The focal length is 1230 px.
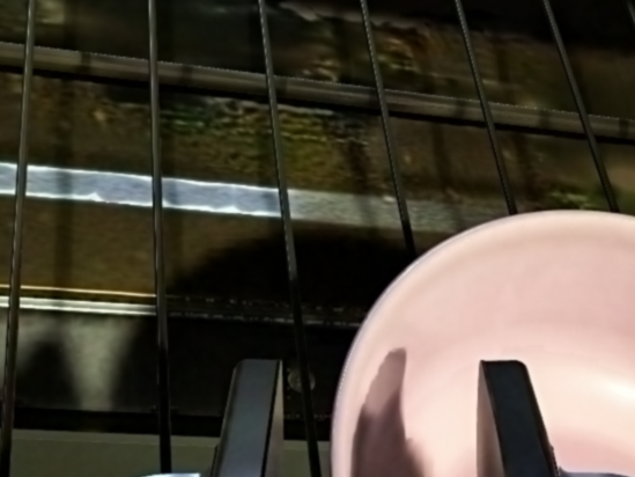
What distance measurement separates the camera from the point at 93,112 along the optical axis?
354 millimetres

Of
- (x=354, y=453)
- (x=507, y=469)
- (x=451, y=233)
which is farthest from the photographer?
(x=451, y=233)

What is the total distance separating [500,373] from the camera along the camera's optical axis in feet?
0.575

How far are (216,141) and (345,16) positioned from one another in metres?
0.075

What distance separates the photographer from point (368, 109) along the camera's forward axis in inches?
15.18

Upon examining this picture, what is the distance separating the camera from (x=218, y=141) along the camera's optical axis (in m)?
0.361

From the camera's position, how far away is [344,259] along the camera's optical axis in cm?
34.3

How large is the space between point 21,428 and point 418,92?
17.1 cm

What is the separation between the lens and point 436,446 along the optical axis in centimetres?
22.7

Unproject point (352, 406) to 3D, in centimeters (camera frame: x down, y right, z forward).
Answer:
(2.6, 0.5, 18.7)

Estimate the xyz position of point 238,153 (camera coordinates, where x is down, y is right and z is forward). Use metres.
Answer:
(-0.025, -0.023, 0.361)

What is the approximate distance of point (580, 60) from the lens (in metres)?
0.427

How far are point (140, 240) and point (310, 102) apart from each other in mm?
81

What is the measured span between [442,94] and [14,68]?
0.135 m

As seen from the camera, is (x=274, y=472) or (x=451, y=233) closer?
(x=274, y=472)

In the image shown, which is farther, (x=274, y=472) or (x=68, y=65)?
(x=68, y=65)

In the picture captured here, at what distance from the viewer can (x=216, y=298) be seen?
32.4 centimetres

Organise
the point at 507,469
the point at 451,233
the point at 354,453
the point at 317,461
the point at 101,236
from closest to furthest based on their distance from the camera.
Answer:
the point at 507,469 → the point at 354,453 → the point at 317,461 → the point at 101,236 → the point at 451,233

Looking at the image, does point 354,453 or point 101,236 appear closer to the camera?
point 354,453

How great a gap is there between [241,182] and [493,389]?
19.3cm

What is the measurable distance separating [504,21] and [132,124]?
0.480 ft

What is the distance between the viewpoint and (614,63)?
0.432 meters

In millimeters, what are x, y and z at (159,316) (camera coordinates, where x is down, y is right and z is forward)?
(15, -30, 233)
